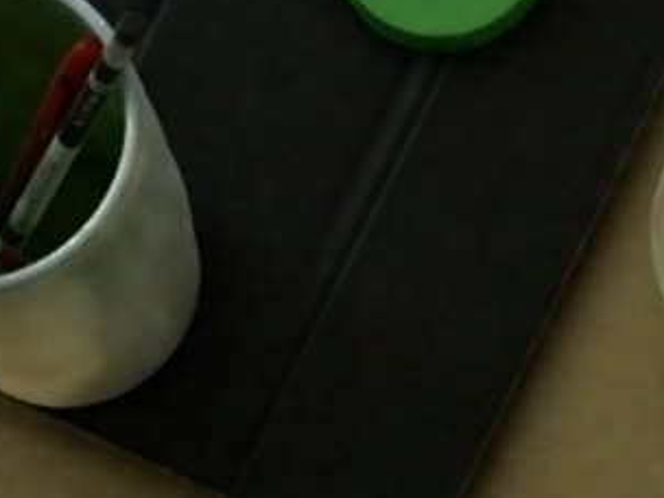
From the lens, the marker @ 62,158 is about 4.7 feet away.
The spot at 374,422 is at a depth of 5.0 feet.
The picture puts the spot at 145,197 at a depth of 4.7 feet.
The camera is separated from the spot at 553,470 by 5.0 feet.
